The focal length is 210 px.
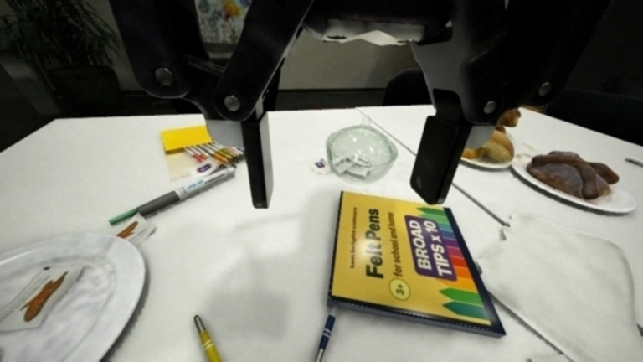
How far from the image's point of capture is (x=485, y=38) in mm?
60

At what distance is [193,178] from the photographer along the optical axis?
1.144ft

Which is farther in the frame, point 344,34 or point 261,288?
point 261,288

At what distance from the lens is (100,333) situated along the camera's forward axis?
0.562 ft

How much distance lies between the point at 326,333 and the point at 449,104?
0.651 ft

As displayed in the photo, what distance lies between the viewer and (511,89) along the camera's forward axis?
78 mm

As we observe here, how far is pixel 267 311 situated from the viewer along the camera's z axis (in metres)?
0.202

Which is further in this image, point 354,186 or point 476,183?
point 476,183

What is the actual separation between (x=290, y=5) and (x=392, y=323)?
0.807 feet

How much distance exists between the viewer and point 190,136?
0.442 meters

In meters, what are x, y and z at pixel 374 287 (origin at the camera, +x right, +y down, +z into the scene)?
(0.054, 0.108, 0.212)

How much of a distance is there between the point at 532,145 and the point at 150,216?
86.2 cm

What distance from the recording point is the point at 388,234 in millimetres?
263

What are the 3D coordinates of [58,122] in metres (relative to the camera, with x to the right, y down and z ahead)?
(-0.582, -0.129, 0.464)

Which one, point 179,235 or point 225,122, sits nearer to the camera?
point 225,122

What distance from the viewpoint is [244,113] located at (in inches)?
2.65

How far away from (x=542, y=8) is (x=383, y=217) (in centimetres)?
23.5

